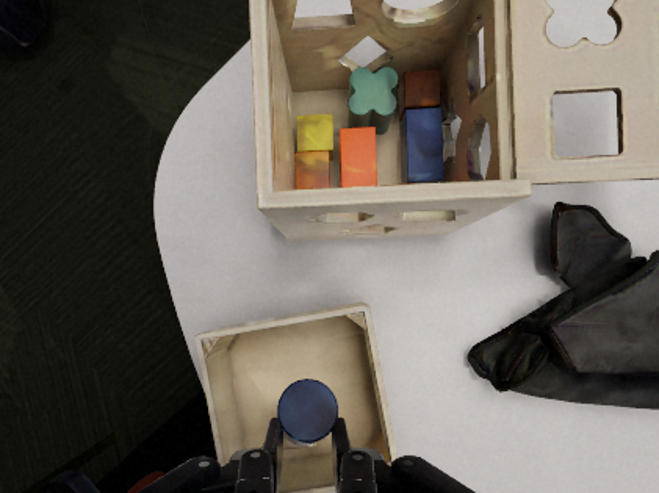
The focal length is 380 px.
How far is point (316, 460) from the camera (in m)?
0.325
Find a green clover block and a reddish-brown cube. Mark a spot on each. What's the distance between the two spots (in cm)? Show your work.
Green clover block: at (374, 99), depth ≈ 29.0 cm
Reddish-brown cube: at (412, 89), depth ≈ 30.0 cm
Offset across the image ≈ 3.4 cm
Depth offset = 30.0 - 29.0 = 1.0 cm
Straight-line distance = √(offset across the image² + depth offset²) = √(3.4² + 1.0²) = 3.5 cm
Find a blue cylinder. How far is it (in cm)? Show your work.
Pixel: (312, 423)
Edges: (307, 379), (307, 445)
Span in the image = 445 - 379 = 66 px
Physical span ≈ 3.0 cm
Depth = focal length × physical span / span in the image = 380 × 3.0 / 66 = 17.3 cm
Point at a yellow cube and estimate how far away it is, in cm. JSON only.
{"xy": [321, 125], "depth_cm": 30.6}
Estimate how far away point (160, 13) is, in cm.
110.3
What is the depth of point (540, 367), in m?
0.293
